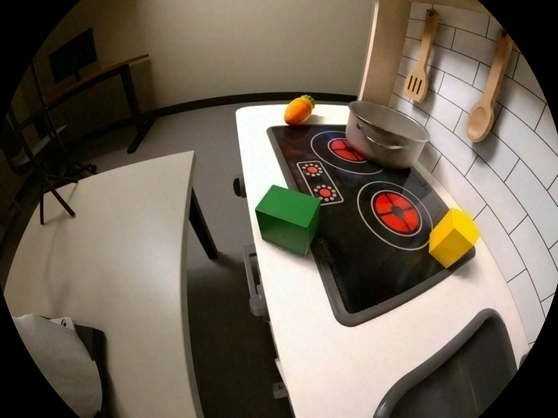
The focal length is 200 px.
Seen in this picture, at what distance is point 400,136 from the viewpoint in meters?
0.18

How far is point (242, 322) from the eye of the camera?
1.896 feet

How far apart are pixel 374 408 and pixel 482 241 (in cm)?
23.2

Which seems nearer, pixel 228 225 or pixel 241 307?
pixel 241 307

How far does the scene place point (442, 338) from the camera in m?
0.09

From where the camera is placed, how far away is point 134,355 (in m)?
0.16

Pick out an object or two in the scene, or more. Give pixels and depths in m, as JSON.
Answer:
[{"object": "wooden spoon", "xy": [484, 117], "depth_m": 0.115}, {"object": "green block", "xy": [296, 232], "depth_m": 0.124}, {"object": "yellow block", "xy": [461, 224], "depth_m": 0.116}, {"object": "silver pot", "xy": [391, 143], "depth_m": 0.193}, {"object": "toy carrot", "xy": [304, 106], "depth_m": 0.276}, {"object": "wooden slotted spatula", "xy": [416, 79], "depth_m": 0.197}]

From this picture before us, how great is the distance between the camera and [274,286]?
131mm

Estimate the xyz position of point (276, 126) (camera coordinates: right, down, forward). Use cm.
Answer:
(-0.4, -12.3, 28.1)

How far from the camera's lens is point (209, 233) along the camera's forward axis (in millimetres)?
641

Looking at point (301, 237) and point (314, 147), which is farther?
point (314, 147)

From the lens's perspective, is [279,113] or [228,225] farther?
[228,225]

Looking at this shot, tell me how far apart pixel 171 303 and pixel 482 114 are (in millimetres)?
444

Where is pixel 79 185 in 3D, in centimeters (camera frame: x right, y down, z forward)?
(-57.9, -6.9, 36.7)

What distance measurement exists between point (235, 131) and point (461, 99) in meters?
1.47

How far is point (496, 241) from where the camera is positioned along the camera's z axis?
0.14 metres

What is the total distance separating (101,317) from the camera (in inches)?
7.06

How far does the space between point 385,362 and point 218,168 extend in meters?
1.16
